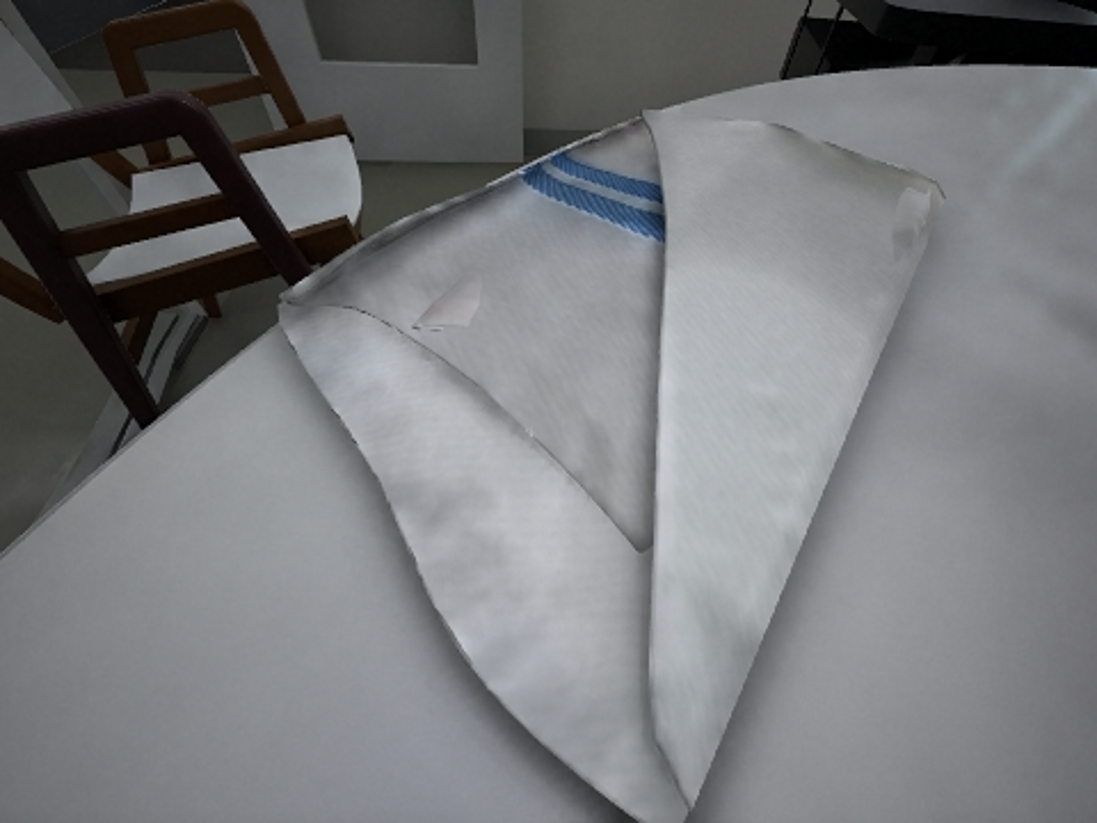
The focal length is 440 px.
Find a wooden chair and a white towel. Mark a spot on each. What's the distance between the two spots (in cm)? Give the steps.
Wooden chair: pixel (302, 190), depth ~ 83.3 cm
White towel: pixel (547, 360), depth ~ 8.4 cm
Difference in the image plane ~ 62.4 cm
Depth difference = 83.3 - 8.4 = 74.9 cm
Total distance = sqrt(difference in the image plane**2 + depth difference**2) = sqrt(62.4**2 + 74.9**2) = 97.5 cm
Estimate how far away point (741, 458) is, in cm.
7.1
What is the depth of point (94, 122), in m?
0.473
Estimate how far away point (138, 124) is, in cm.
48.5
